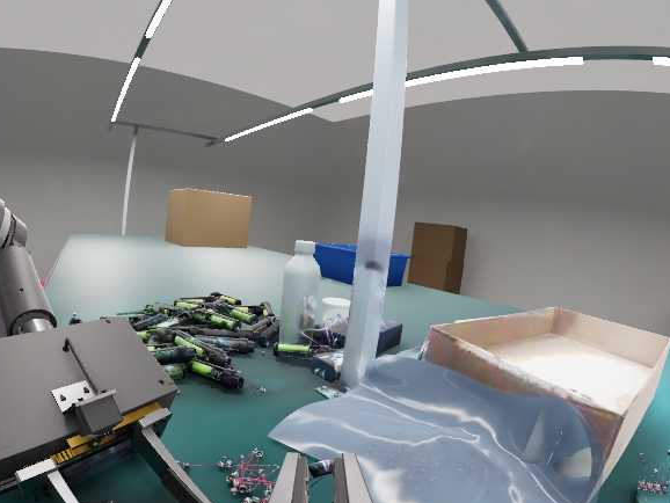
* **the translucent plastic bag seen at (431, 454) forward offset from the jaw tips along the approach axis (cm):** 18.6
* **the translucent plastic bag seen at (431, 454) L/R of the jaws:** right
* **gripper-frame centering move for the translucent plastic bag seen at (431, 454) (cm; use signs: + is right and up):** 10.3, -9.6
